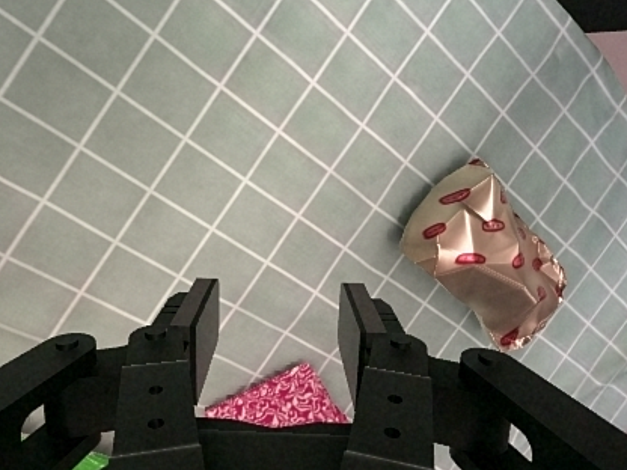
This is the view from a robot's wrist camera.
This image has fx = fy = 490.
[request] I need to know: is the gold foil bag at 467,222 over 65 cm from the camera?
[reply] No.
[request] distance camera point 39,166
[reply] 26.4 cm.
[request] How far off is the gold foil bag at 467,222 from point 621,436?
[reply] 26.8 cm.
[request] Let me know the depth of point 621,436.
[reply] 8.8 cm.
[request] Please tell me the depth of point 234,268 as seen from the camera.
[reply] 33.5 cm.
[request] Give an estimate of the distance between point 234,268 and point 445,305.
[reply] 19.2 cm.
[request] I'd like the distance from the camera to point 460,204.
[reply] 35.1 cm.
